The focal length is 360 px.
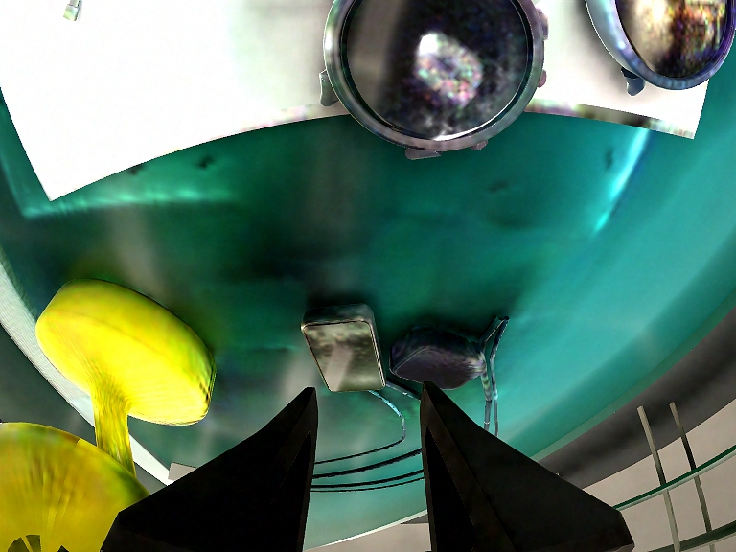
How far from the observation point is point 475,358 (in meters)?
0.133

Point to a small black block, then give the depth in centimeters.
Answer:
(421,362), 13.1 centimeters

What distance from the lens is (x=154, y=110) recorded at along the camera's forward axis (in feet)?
0.238

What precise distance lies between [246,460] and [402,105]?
76mm

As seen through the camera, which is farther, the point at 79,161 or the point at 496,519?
the point at 79,161

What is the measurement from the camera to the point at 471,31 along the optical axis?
5.3 centimetres

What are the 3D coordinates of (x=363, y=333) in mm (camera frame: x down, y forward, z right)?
(20, 121, -1)

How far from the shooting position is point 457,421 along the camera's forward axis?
75 millimetres

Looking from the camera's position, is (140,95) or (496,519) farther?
(140,95)

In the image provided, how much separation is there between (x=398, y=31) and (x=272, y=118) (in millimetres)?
37

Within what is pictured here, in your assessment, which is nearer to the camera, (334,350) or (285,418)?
(285,418)

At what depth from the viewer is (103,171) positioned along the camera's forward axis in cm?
8.3

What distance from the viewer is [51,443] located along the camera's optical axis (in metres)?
0.082

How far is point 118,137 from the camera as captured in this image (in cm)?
7.6

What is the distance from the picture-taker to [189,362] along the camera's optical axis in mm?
129

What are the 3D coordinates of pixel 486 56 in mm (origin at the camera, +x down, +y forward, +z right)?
(-42, 56, 22)

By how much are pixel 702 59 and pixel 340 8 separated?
0.281 ft

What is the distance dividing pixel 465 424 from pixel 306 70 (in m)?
0.087
